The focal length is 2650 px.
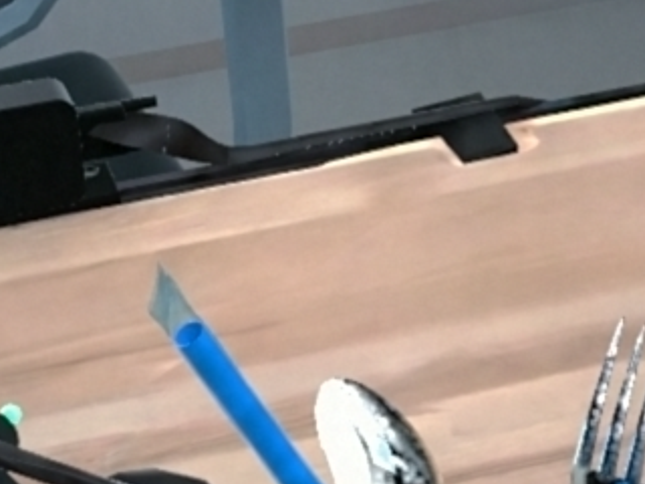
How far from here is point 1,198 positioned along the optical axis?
42.47 inches

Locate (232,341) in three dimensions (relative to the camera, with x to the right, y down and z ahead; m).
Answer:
(-0.034, 0.038, 1.005)

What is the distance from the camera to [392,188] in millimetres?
1095

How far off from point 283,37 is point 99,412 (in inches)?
31.07

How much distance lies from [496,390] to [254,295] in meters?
0.115

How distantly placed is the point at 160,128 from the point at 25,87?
0.190 feet

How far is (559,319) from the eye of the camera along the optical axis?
1.005 meters

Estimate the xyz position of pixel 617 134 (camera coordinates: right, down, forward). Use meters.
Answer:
(0.125, -0.045, 1.121)

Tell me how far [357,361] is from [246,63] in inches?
29.98

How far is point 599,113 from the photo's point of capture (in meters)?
1.137

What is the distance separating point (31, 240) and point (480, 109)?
0.204 m

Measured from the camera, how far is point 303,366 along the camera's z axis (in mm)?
988

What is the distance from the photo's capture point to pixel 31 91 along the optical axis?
1079 millimetres

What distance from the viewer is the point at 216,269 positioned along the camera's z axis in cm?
105.0

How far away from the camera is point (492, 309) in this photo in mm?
1013

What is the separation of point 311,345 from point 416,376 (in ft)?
0.149

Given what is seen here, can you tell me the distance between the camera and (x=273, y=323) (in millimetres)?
1014

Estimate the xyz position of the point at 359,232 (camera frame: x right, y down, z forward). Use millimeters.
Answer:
(15, -4, 1066)
